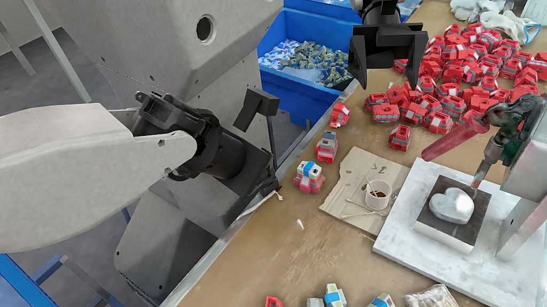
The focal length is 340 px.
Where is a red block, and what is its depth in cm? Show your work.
Location: (379, 116)
Endpoints: (372, 113), (399, 113)
Size in the image = 399 − 372 = 27 px
Physical size ≈ 5.2 cm
Depth = focal length × physical size ÷ size in the image = 340 × 5.2 ÷ 27 = 65.5 cm
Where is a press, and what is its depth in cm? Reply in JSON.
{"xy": [498, 223], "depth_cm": 49.8}
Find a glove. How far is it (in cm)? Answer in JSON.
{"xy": [516, 30], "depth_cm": 83.6}
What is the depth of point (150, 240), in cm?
93.0
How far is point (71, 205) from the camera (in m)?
0.275
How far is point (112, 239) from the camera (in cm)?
143.1
